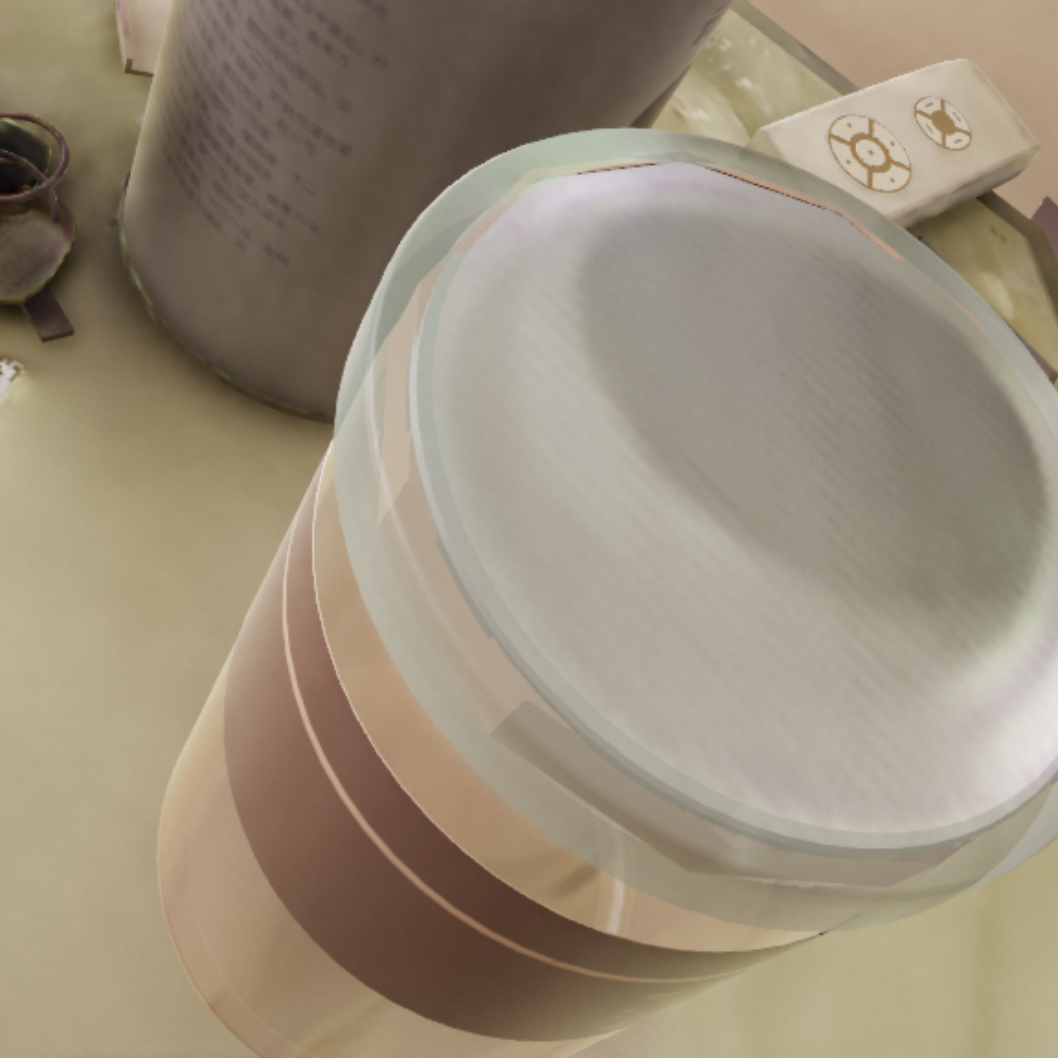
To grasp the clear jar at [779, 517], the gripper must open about 10.2 centimetres.
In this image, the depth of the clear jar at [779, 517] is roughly 15.9 centimetres.
